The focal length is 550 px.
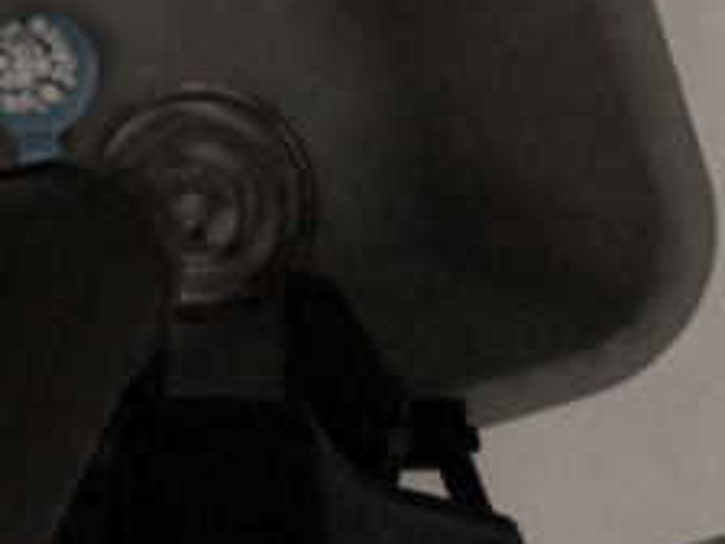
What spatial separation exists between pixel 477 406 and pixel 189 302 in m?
0.100

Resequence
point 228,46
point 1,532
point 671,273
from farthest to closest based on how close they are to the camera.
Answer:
point 228,46 → point 671,273 → point 1,532

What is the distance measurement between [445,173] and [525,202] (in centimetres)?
2.9

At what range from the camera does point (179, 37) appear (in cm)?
17.5

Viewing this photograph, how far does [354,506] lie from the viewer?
99mm

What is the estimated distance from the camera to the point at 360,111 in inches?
7.74

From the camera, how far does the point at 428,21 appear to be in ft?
0.622

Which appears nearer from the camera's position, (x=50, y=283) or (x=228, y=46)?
(x=50, y=283)

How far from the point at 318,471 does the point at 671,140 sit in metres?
0.117

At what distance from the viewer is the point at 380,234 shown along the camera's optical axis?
0.212 meters

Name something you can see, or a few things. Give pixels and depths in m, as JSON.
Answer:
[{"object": "blue brush", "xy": [21, 53], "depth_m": 0.146}]

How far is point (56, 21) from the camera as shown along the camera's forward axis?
15.9cm

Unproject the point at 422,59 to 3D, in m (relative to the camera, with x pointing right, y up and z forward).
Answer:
(0.021, 0.079, 0.195)

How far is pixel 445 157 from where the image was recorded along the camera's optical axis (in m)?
0.208

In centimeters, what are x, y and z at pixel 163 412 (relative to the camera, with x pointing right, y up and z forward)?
(-2.9, -1.8, 7.9)

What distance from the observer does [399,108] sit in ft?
0.653

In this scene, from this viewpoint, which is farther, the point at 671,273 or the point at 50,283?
the point at 671,273

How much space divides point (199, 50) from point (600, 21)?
12.3 cm
